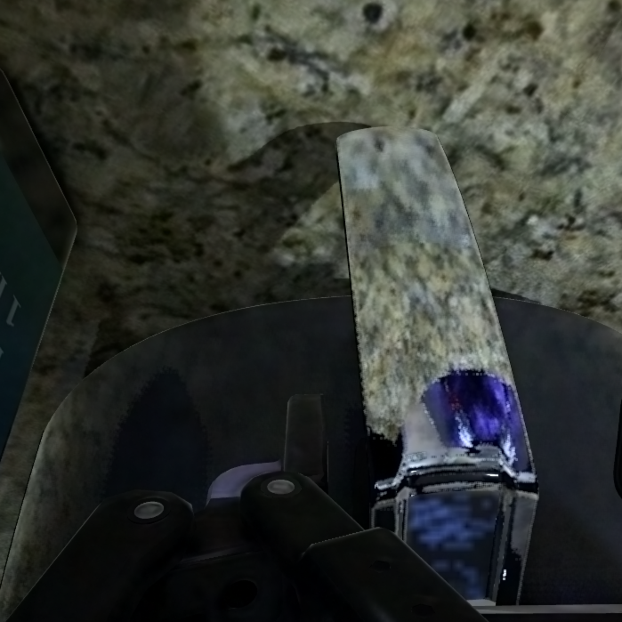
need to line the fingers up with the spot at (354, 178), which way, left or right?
left
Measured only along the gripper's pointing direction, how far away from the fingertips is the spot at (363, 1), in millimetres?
99
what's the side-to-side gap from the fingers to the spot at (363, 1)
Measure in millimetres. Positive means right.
-18
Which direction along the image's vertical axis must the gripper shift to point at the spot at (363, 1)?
up
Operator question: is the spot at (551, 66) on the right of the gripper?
Yes.
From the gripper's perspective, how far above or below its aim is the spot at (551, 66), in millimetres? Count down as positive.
-71
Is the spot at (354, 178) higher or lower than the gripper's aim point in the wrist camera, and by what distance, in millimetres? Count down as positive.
-44
